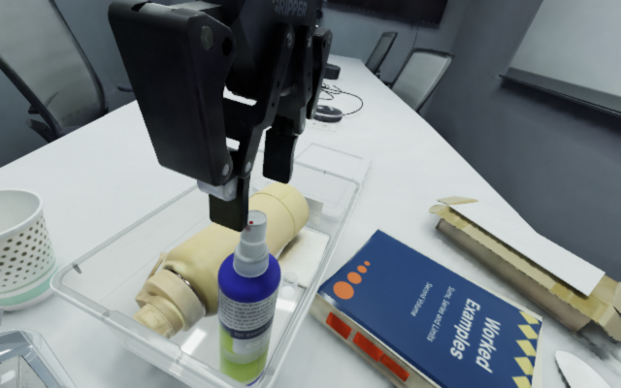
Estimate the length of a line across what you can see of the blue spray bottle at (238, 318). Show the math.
Real size ~ 4.7 cm
Endpoints: (217, 318), (273, 320)
Size in the image = sqrt((273 - 217)**2 + (320 - 318)**2) = 56 px
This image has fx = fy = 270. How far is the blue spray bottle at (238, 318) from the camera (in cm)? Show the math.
Distance = focal length * real size / size in the image = 270 * 4.7 / 56 = 22.7 cm
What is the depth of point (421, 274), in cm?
37.8
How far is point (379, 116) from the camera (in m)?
1.20
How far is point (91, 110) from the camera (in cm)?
119.2
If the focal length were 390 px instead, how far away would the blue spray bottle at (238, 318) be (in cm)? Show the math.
Distance = focal length * real size / size in the image = 390 * 4.7 / 56 = 32.7 cm
